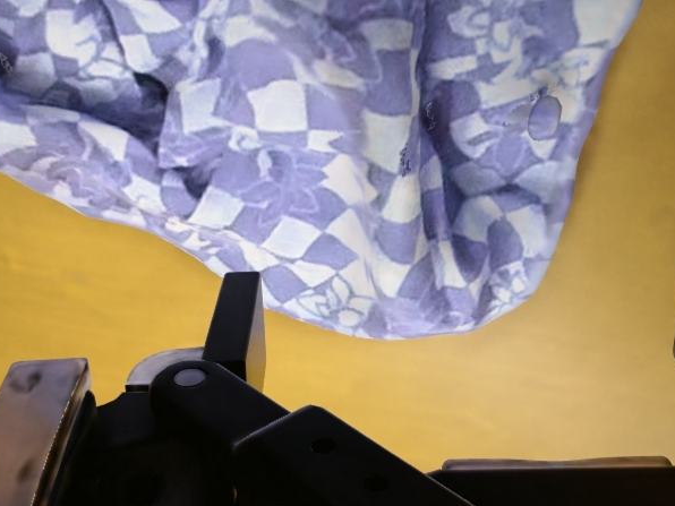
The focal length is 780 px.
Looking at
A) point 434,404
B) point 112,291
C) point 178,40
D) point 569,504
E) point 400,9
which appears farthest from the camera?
point 112,291

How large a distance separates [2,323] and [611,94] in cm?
27.7

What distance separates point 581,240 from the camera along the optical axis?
0.262 m

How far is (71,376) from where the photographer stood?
4.28 inches

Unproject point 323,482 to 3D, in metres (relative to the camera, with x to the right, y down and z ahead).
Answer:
(-0.002, 0.025, 0.086)

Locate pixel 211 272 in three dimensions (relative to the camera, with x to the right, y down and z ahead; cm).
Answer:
(-5.0, 0.8, 31.2)

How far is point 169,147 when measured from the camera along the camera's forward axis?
24.6 cm

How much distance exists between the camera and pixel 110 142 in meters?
0.246

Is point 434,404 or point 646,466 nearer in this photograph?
point 646,466

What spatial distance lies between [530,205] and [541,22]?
6.1 centimetres

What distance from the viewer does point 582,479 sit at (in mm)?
96

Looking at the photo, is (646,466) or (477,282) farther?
(477,282)

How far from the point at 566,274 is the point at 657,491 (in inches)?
7.12

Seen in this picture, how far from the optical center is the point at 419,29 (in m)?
0.189

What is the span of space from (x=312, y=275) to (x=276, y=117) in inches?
3.04

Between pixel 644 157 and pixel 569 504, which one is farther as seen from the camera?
pixel 644 157

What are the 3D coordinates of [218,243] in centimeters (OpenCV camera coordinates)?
(-4.4, -0.3, 28.9)

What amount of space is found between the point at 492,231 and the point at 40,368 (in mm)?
152

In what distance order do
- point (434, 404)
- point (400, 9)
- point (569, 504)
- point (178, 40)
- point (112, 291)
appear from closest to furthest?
1. point (569, 504)
2. point (400, 9)
3. point (178, 40)
4. point (434, 404)
5. point (112, 291)

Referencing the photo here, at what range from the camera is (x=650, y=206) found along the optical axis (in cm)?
25.1

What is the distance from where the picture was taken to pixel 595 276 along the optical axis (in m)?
0.266

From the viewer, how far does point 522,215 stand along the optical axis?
0.231 m

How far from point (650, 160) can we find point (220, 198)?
136mm
